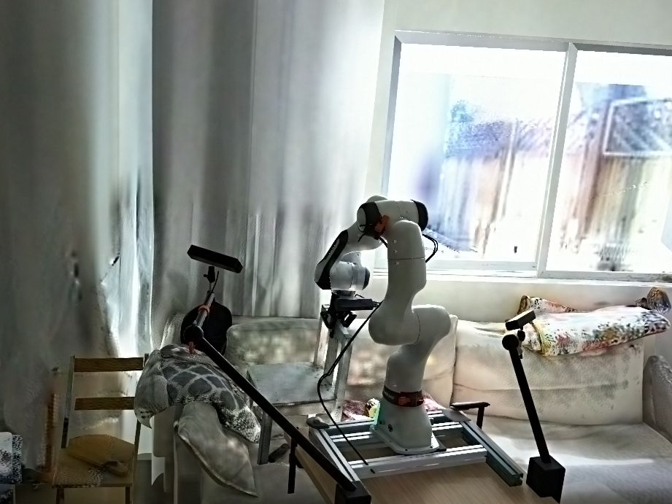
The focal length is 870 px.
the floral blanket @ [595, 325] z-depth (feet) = 12.0
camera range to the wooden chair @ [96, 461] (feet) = 10.5
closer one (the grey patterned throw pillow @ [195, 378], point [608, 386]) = grey patterned throw pillow @ [195, 378]
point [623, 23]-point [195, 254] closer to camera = point [195, 254]
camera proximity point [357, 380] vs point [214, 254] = point [214, 254]
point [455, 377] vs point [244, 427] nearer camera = point [244, 427]
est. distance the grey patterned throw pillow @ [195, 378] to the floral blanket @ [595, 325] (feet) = 5.6
